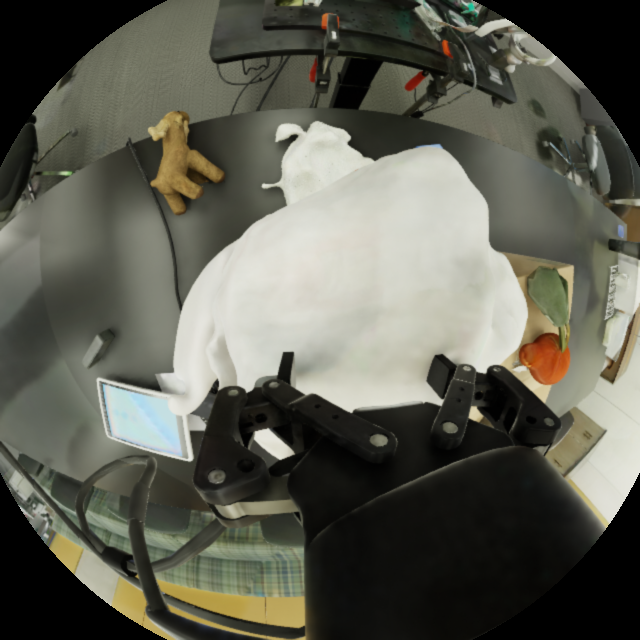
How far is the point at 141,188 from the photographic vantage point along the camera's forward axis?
0.363 meters

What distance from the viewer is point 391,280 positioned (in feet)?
0.455

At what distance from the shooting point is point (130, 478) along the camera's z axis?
0.617m

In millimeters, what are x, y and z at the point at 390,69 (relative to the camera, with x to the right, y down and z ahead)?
(410, -1457, 837)

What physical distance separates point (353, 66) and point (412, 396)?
613mm

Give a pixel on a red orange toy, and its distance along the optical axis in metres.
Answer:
(543, 360), 0.236 metres

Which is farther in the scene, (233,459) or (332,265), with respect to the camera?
(332,265)

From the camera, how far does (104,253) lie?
389mm

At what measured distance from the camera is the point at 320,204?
0.550 ft

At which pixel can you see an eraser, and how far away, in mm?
[97, 344], 400 mm

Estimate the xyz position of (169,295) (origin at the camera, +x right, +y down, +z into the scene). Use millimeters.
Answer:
(-316, -51, 445)

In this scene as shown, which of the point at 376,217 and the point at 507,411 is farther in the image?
the point at 376,217

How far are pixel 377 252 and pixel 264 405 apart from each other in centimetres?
10.5

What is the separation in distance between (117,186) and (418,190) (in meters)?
0.592

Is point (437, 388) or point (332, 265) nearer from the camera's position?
point (437, 388)

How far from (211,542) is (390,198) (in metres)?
0.195

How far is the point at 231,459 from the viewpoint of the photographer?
0.063m

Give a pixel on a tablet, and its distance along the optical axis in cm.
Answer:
(132, 425), 45.7 cm

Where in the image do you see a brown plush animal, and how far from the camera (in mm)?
[175,139], 290 mm

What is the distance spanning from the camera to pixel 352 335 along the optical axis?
152mm

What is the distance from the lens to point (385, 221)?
5.33 inches
